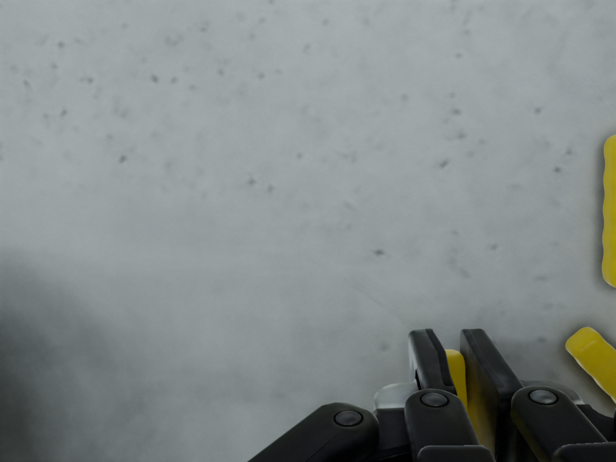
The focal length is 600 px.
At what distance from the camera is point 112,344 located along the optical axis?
214mm

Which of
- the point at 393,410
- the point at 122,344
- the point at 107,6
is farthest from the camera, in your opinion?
the point at 122,344

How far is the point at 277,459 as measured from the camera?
0.343 ft

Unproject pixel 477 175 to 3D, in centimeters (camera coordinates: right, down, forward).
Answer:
(5.6, -1.8, 20.0)

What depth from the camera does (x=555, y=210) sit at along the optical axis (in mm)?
201

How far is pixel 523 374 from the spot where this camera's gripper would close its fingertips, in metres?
0.06

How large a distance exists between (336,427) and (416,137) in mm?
112

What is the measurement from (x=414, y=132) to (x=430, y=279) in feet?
0.17

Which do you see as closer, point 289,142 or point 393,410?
point 393,410

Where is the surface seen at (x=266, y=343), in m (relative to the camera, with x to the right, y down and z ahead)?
(-0.015, 0.040, 0.213)

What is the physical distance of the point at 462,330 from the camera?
6.38 inches

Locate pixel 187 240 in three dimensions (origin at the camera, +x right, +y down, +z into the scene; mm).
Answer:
(-41, 3, 206)

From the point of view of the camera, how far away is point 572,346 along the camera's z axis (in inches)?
7.95

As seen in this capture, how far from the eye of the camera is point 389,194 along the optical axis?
0.20 metres

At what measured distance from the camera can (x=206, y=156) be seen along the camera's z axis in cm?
20.1

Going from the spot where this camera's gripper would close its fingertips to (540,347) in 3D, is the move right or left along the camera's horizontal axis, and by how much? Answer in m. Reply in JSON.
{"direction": "right", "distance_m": 0.043}

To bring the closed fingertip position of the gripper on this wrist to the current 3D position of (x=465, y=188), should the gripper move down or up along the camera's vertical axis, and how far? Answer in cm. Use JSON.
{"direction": "up", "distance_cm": 5.0}

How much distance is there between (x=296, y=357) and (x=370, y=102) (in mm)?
92

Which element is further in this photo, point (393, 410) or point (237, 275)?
point (237, 275)

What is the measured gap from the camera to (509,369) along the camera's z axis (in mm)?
139

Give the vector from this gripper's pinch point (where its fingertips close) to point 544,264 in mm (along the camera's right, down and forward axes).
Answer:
(42, -24, 37)

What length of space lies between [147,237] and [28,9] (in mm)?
82

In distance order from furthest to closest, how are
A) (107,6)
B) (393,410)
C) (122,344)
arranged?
1. (122,344)
2. (107,6)
3. (393,410)

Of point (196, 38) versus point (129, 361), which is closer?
point (196, 38)

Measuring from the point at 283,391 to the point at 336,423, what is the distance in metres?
0.10

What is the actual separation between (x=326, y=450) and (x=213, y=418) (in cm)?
12.1

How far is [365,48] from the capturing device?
193 millimetres
